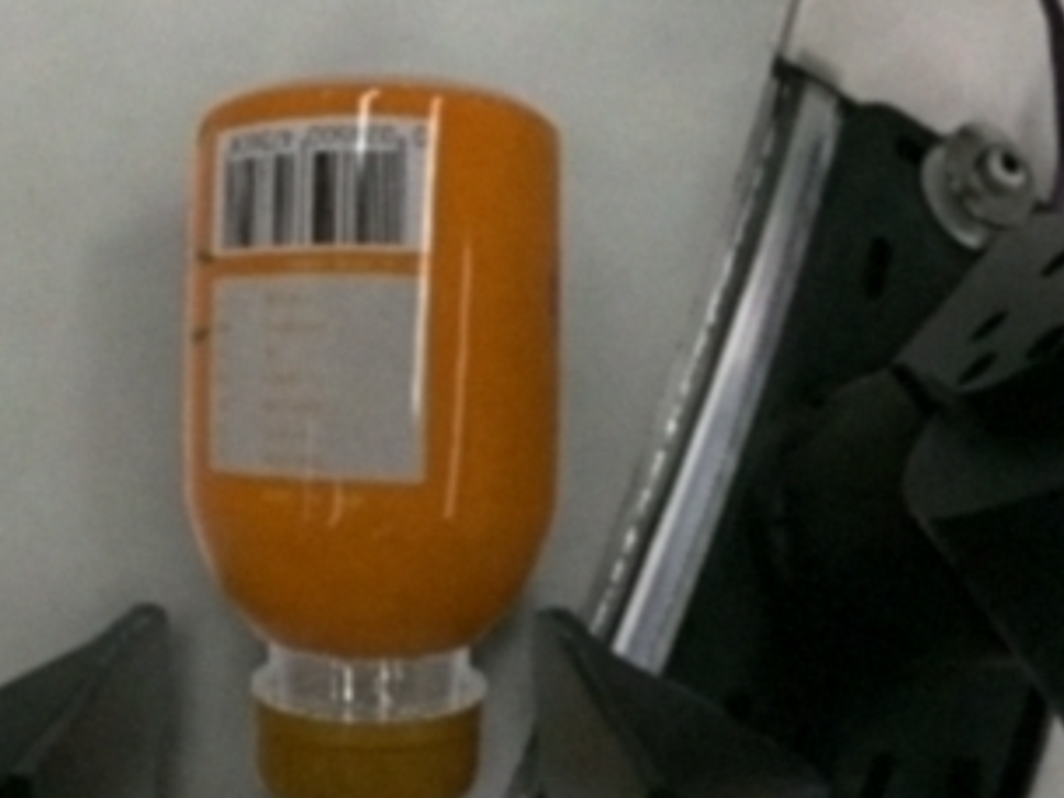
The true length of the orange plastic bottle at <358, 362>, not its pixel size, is one hundred five millimetres.
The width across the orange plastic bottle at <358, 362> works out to fifty-nine millimetres.
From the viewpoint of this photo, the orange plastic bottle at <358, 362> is one hundred fifty-five millimetres away.
